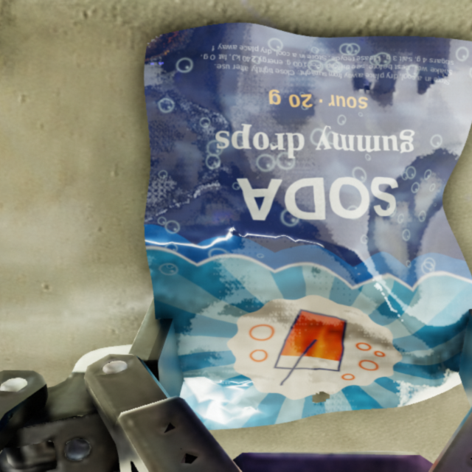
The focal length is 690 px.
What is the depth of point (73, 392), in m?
0.139
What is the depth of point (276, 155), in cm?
14.7
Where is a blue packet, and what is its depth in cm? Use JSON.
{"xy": [287, 164], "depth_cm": 14.7}
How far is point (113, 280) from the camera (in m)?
0.190
